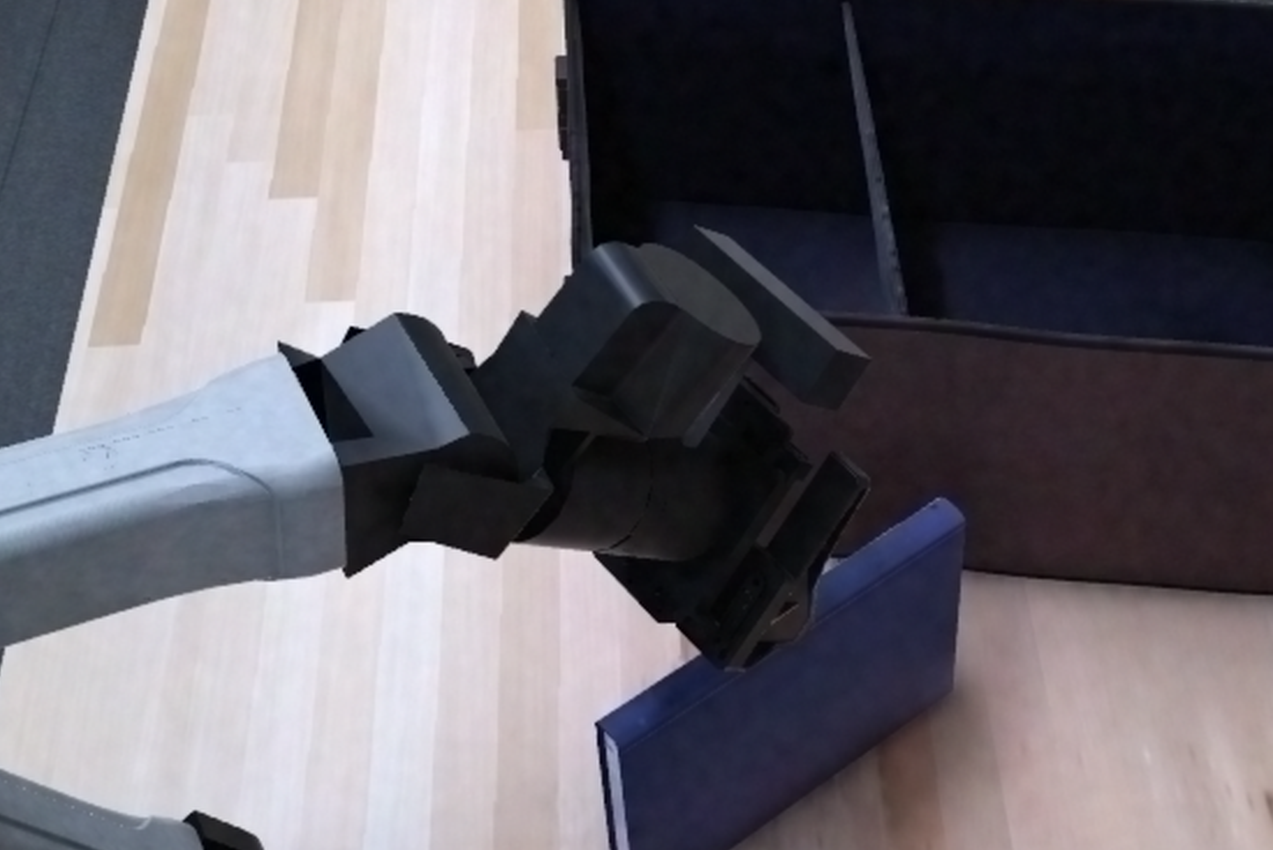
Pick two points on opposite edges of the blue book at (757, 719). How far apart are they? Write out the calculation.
Physical size ~ 21.7 cm
Endpoints: (606, 826), (960, 576)
Size in the image = sqrt((960 - 606)**2 + (826 - 576)**2) = 433 px
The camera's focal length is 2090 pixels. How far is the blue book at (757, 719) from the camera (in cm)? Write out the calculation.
Depth = focal length * physical size / size in the image = 2090 * 21.7 / 433 = 104.7 cm
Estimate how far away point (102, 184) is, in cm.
259.3
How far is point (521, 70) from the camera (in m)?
1.509
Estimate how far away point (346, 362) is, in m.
0.732
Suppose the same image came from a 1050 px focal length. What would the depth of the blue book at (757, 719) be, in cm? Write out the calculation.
Depth = focal length * physical size / size in the image = 1050 * 21.7 / 433 = 52.6 cm
